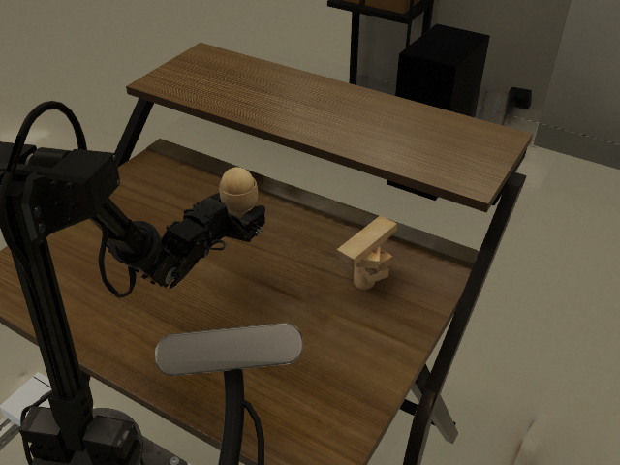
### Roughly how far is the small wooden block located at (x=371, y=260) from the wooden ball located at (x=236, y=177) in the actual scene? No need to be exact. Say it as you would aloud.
Twenty-one centimetres.

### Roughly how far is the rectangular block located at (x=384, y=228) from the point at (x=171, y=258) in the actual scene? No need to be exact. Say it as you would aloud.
Thirty centimetres.

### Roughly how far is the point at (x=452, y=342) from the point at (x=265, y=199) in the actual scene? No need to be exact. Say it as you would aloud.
Thirty-nine centimetres.

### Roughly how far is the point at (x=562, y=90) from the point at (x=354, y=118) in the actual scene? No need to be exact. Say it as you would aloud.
One hundred sixty centimetres.

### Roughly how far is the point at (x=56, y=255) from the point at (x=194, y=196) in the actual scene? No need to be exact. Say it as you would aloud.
Twenty-four centimetres.

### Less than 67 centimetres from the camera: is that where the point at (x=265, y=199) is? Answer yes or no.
No.

